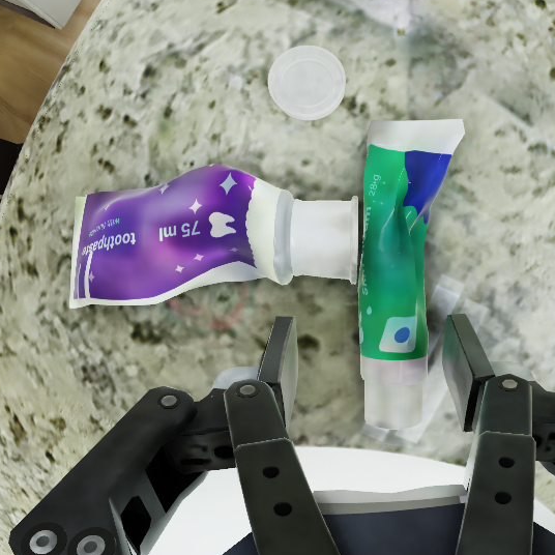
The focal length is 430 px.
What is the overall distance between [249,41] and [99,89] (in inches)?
3.06

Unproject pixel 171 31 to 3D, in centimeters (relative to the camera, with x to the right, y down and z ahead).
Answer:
(-5.4, -11.1, 17.3)

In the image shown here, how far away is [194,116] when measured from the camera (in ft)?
0.569

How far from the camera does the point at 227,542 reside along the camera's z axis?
314mm

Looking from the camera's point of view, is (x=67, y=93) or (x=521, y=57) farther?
(x=67, y=93)

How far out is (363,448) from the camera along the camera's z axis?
0.172m

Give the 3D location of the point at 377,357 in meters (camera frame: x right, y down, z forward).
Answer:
(0.034, 0.029, 0.145)

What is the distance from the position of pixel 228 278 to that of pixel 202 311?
0.85 inches

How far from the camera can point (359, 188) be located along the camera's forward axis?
0.163 meters

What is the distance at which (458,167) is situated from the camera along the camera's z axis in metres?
0.155

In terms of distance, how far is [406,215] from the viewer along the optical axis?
0.143 metres

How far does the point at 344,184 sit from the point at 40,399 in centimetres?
18.9

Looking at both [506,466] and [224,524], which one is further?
[224,524]

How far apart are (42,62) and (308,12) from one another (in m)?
1.353

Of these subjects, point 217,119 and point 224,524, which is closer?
point 217,119

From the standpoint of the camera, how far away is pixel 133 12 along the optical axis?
0.177 m

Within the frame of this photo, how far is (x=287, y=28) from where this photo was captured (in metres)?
0.163

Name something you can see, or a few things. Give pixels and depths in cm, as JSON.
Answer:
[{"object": "green toothpaste tube", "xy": [393, 350], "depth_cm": 14.2}, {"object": "purple toothpaste tube", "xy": [137, 269], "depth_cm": 15.8}]
